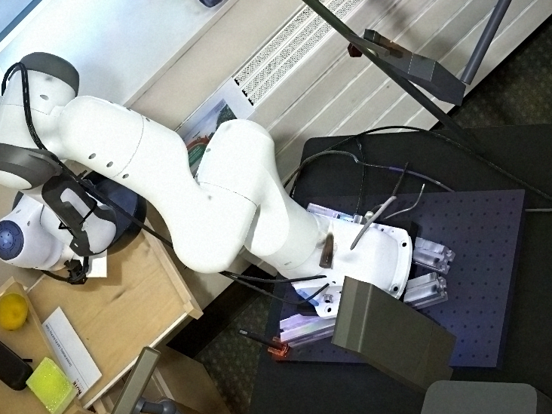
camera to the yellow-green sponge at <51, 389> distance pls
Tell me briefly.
It's roughly 3.21 m from the lens.
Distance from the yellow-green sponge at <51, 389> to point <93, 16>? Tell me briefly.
~0.84 m
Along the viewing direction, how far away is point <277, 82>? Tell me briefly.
3.38 m from the camera.
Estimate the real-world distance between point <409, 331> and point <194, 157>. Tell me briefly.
~0.96 m
